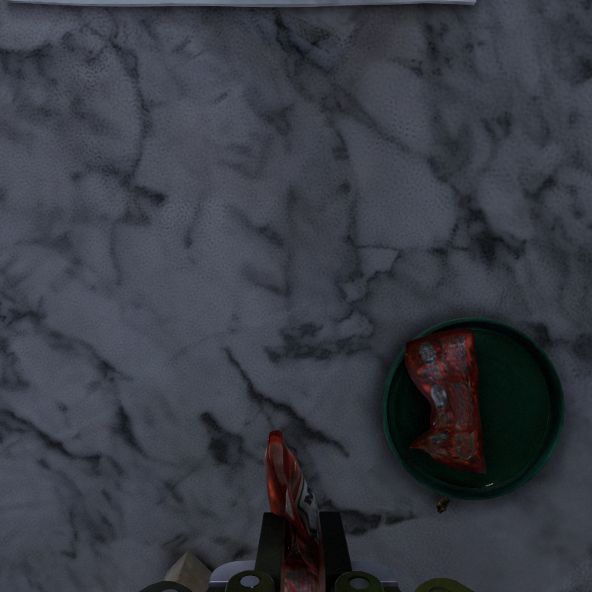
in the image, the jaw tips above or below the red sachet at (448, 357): Below.
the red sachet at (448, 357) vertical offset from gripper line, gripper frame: 5.2 cm up.
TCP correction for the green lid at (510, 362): 10.2 cm right, 4.8 cm up.
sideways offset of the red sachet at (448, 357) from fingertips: 6.9 cm right.
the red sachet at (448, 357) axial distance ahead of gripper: 6.8 cm.
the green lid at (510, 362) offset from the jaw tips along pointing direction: 7.5 cm.
